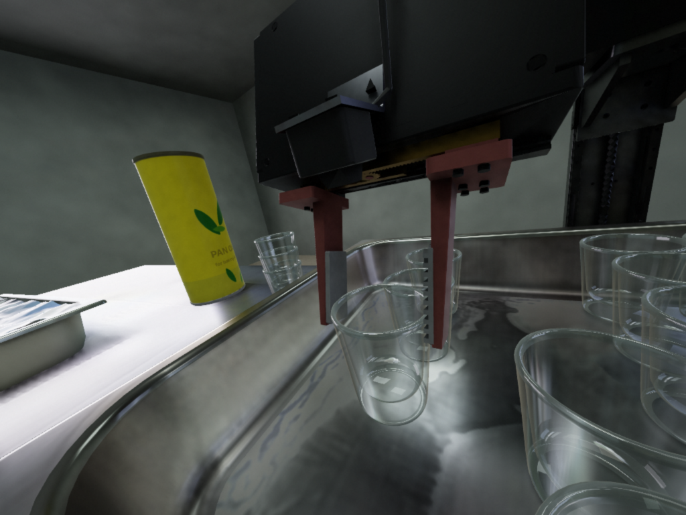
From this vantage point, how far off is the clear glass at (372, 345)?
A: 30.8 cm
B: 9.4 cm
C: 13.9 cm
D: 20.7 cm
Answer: B
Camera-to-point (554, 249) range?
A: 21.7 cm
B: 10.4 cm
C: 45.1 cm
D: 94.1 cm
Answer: A
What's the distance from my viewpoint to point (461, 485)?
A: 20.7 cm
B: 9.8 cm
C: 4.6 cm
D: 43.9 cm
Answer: B
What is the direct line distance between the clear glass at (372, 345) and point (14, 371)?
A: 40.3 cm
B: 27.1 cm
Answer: A
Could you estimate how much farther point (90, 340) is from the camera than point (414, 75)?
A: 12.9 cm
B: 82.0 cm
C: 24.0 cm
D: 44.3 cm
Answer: C
